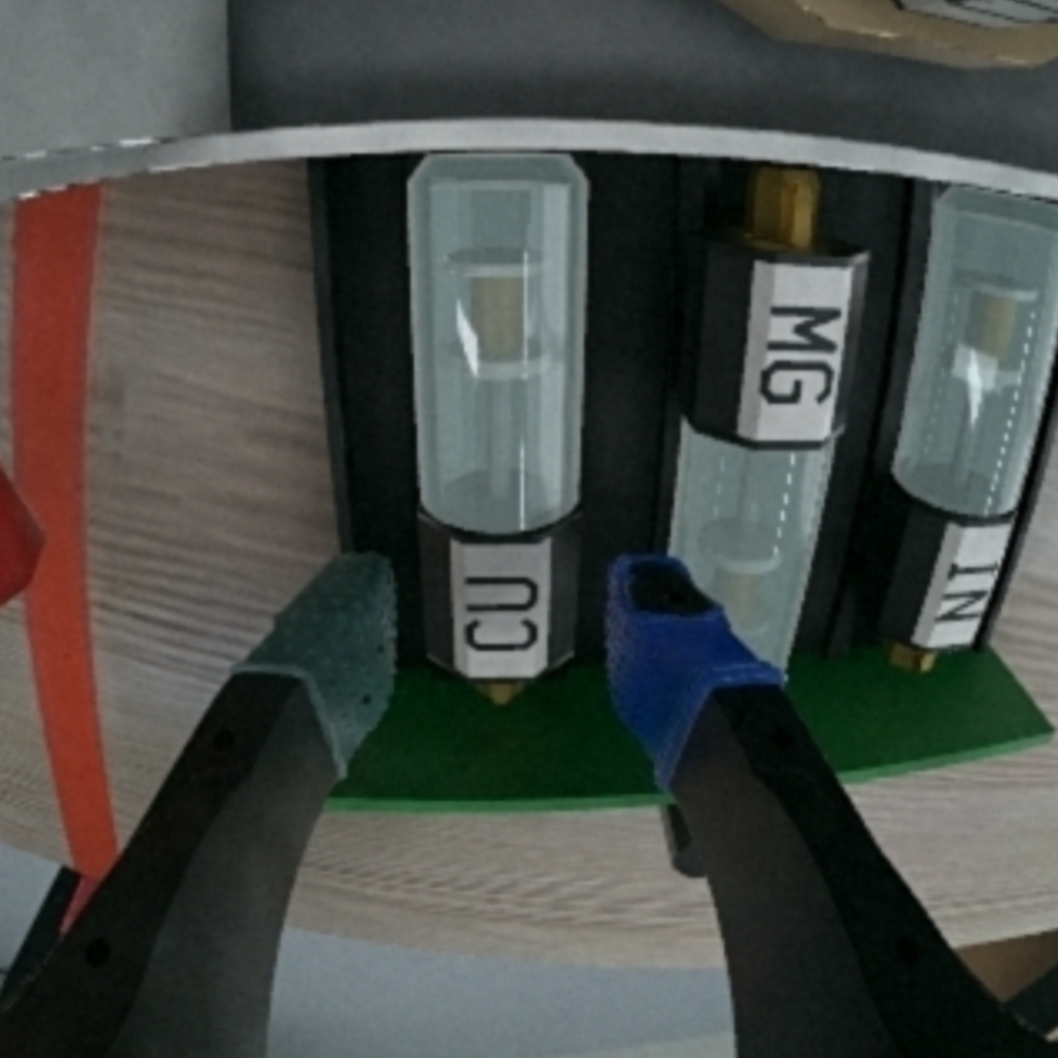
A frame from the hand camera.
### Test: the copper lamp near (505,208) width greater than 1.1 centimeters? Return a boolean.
true

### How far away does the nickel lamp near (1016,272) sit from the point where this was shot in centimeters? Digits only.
10.6

